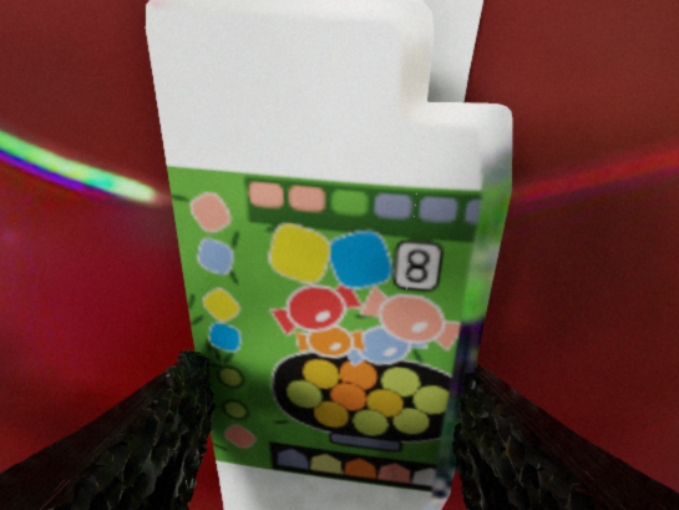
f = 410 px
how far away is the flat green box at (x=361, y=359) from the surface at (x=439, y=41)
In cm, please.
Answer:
6.8 centimeters
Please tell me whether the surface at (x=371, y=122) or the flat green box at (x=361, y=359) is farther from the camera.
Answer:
the flat green box at (x=361, y=359)
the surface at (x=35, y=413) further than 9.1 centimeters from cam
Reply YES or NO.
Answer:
YES
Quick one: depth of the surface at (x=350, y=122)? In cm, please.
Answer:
6.7 centimeters
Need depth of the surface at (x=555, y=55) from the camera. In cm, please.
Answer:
9.0 centimeters
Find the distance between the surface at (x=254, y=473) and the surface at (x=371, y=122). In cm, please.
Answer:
9.3 centimeters
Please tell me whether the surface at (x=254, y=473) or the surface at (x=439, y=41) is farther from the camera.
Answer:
the surface at (x=254, y=473)
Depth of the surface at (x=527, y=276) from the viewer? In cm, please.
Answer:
12.0 centimeters
